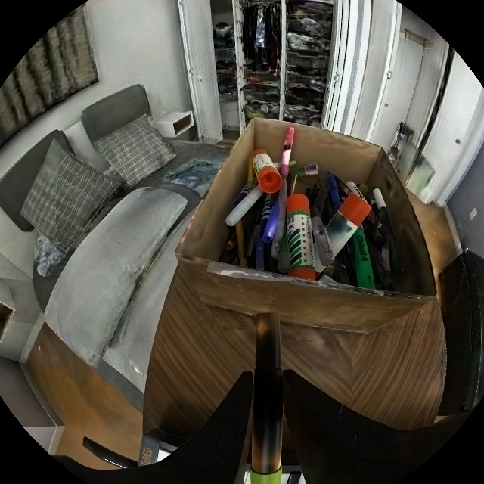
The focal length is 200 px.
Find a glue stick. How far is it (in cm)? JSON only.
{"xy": [306, 267], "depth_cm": 17.0}
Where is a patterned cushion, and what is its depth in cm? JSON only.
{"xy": [76, 197], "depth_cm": 73.2}
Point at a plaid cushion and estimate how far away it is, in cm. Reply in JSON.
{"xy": [144, 150], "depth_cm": 108.9}
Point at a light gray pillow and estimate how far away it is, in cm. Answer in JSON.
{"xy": [91, 311], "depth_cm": 39.5}
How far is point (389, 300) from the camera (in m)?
0.10
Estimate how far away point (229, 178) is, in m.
0.20
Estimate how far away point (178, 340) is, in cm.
18.4
